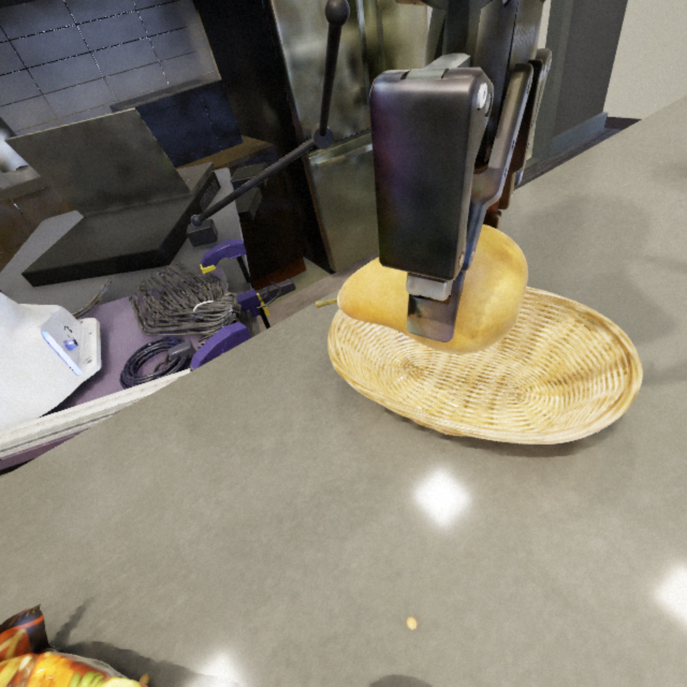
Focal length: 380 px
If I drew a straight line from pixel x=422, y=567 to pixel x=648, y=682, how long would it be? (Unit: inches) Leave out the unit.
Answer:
4.4
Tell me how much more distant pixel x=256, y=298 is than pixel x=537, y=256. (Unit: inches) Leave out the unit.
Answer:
7.6
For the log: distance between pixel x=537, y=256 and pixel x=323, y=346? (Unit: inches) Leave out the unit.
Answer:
10.7
